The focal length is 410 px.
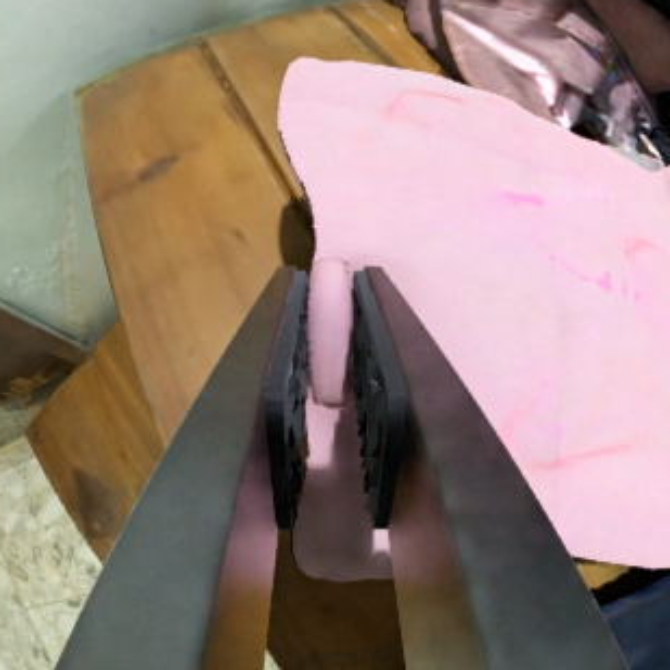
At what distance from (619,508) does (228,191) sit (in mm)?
209

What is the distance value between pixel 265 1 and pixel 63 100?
0.162 meters

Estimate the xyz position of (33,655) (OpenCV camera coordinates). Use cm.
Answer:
(-88.4, 95.1, 69.6)

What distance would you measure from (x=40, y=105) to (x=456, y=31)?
281 mm

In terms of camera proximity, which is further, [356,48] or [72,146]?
[72,146]

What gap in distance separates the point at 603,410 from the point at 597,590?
0.347 feet

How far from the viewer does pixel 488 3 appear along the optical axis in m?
0.174

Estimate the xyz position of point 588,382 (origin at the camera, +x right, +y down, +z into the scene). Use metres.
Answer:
(0.083, 0.015, 0.115)

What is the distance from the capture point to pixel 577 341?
11.7cm

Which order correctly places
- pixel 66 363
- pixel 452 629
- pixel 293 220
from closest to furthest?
pixel 452 629
pixel 293 220
pixel 66 363

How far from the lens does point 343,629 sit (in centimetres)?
13.4

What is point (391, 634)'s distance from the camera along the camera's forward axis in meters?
0.134

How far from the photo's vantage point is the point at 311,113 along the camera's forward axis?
10.9 centimetres

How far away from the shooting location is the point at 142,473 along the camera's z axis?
42.1 centimetres

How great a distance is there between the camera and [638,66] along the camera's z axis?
168mm

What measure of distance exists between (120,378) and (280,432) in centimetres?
48.3

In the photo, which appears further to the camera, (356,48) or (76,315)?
(76,315)

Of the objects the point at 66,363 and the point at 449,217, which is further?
the point at 66,363

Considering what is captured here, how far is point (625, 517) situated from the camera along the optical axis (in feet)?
0.341

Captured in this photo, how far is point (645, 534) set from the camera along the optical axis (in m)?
0.102

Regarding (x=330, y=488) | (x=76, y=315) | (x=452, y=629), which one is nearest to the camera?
(x=452, y=629)

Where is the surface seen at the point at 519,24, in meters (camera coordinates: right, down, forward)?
(0.108, -0.179, 0.171)

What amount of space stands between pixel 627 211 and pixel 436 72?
152 millimetres
